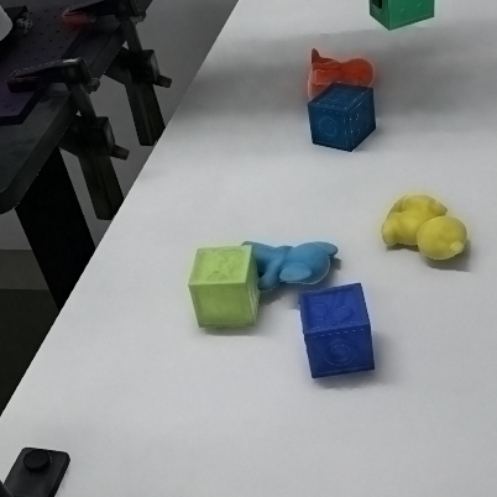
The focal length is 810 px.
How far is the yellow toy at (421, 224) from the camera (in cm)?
77.1
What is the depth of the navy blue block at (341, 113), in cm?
96.5
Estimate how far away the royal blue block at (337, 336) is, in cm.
68.9
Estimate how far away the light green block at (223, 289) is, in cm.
77.0
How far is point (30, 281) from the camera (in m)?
2.184
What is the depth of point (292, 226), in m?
0.860
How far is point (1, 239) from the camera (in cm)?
230.6
